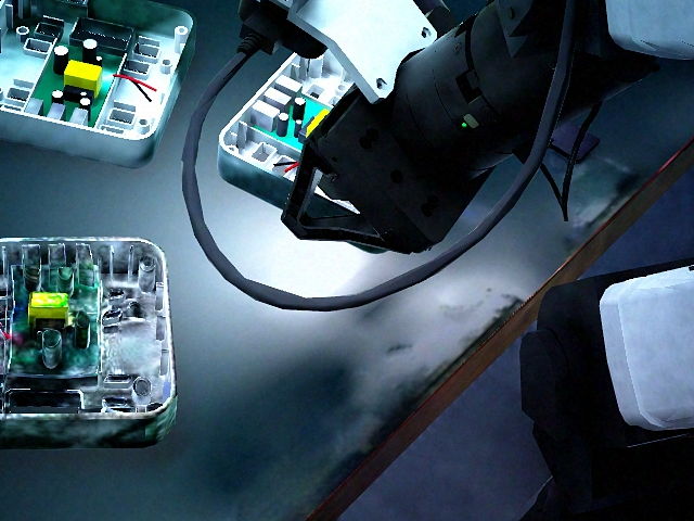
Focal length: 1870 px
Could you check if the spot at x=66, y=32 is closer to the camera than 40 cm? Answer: No.
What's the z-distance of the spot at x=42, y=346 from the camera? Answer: 79.7 cm.
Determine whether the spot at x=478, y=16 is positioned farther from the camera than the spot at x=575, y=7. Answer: Yes.
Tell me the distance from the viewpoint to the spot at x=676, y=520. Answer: 71.4 cm.
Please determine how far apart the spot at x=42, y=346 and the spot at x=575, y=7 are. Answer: 29.0 cm.
